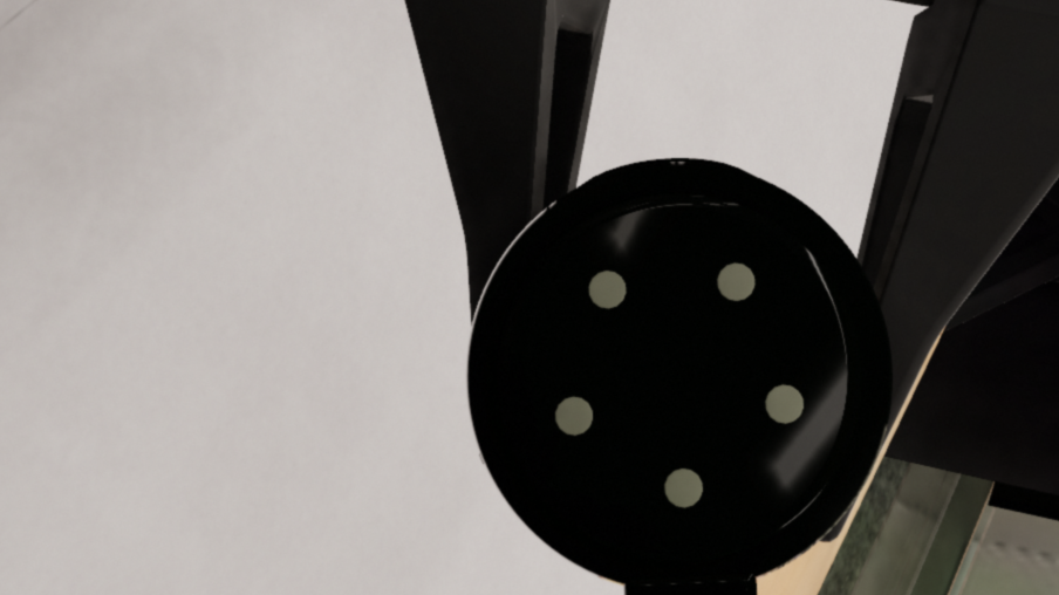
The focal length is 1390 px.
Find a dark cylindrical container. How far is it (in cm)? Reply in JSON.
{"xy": [677, 288], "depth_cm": 12.6}
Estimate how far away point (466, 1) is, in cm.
15.7
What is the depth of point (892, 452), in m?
1.509
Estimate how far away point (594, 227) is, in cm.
12.7
